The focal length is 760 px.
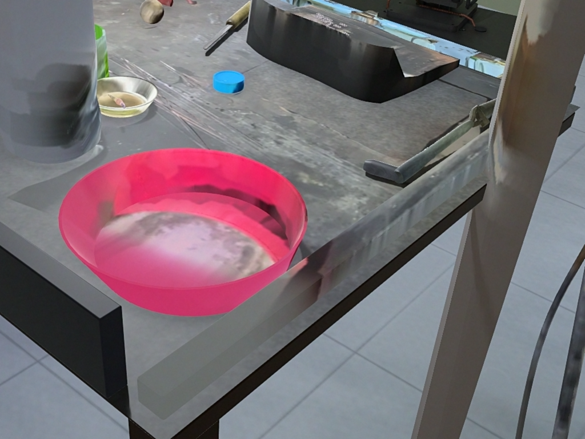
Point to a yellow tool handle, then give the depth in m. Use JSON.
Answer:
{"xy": [244, 11], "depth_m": 0.900}

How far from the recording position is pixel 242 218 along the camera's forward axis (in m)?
0.565

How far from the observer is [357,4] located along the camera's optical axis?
5.941 feet

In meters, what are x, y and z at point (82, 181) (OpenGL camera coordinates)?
(-0.146, 0.026, -0.529)

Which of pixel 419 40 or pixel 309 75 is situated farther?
pixel 419 40

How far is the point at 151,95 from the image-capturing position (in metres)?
0.712

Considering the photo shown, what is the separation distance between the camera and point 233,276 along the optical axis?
50.9 centimetres

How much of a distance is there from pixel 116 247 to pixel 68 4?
0.587ft

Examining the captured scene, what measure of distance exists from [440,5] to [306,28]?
1105 millimetres

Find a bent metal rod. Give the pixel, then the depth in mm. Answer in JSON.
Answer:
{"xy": [429, 152], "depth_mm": 650}

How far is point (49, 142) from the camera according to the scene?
595 mm

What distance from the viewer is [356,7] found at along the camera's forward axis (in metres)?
1.797

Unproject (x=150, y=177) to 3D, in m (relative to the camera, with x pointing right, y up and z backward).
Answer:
(-0.107, 0.032, -0.573)

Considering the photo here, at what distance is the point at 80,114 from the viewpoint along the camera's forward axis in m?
0.601

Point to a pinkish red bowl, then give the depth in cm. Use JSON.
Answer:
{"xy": [211, 216], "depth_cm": 56.4}

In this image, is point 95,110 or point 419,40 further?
point 419,40

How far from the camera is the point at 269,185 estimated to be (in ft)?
1.849

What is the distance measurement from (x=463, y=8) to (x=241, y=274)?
1.458 metres

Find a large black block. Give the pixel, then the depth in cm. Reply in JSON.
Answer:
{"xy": [383, 70], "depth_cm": 73.6}

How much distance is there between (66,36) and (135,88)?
0.171m

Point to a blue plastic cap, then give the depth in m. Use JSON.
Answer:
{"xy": [225, 79], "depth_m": 0.751}

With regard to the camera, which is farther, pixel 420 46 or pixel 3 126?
pixel 420 46
